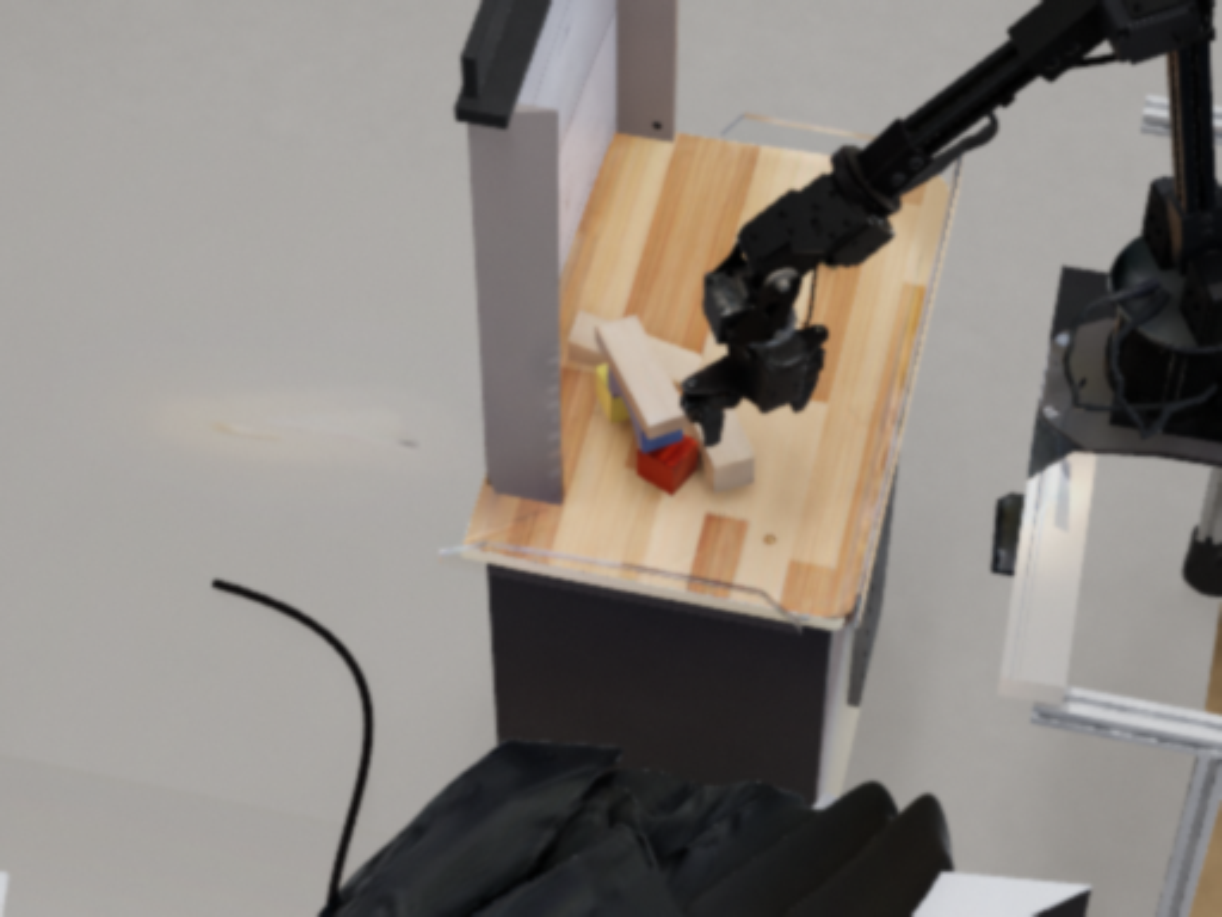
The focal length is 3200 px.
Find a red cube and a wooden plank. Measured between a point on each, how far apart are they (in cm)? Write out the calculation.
Red cube: pixel (679, 464), depth ≈ 207.5 cm
Wooden plank: pixel (626, 347), depth ≈ 207.5 cm
Difference across the image ≈ 8.3 cm
Depth difference = 207.5 - 207.5 = 0.0 cm
Distance = sqrt(difference across the image^2 + depth difference^2) = sqrt(8.3^2 + 0.0^2) = 8.3 cm
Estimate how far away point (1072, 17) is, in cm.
176.9
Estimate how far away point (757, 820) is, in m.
1.948
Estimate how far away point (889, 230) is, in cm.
184.5
